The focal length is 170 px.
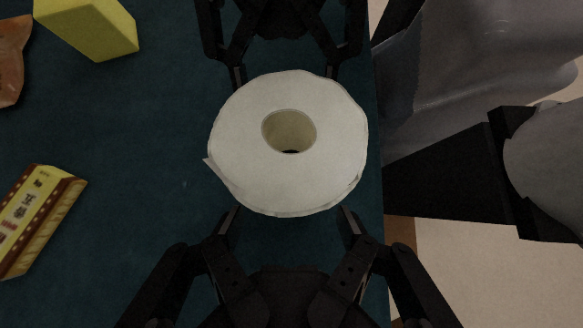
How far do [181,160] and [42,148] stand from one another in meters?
0.21

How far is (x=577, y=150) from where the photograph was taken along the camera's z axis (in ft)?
0.54

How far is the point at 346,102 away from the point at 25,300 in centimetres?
41.7

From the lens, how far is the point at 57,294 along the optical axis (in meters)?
0.20

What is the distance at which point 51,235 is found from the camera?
0.21 metres

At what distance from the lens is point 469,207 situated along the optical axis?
0.834 feet

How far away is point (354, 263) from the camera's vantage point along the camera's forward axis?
88mm

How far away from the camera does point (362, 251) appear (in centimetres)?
10.1

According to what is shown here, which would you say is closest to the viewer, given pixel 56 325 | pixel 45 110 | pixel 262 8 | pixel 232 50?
pixel 262 8

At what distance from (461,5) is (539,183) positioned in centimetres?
30.5

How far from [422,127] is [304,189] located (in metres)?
0.52

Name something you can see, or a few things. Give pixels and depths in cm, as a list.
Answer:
- white roll (271,124): 15.2 cm

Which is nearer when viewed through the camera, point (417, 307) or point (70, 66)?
point (417, 307)

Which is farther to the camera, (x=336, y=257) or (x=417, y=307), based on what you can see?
(x=336, y=257)

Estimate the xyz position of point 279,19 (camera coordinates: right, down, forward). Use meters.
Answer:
(-0.010, -0.123, 0.144)

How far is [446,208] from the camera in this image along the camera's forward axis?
0.29 m

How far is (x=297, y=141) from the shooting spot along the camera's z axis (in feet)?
0.66

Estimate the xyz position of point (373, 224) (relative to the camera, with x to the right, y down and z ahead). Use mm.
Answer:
(101, 75, 209)
